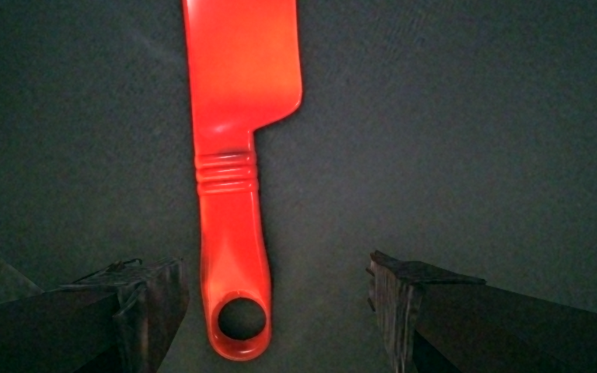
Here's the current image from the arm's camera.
the red knife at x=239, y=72 alignment move from the tool axis - 1.5 cm to the left; 4.7 cm up
the spot at x=206, y=238 offset from gripper (L/R) - 2.8 cm to the left
range to the spot at x=551, y=174 from gripper tips - 11.4 cm
Euclidean distance to the spot at x=516, y=224 from fingertips - 10.1 cm
end effector approach offset of the red knife - 5.0 cm
the spot at x=206, y=238 offset from the jaw tips along pointing direction - 3.4 cm
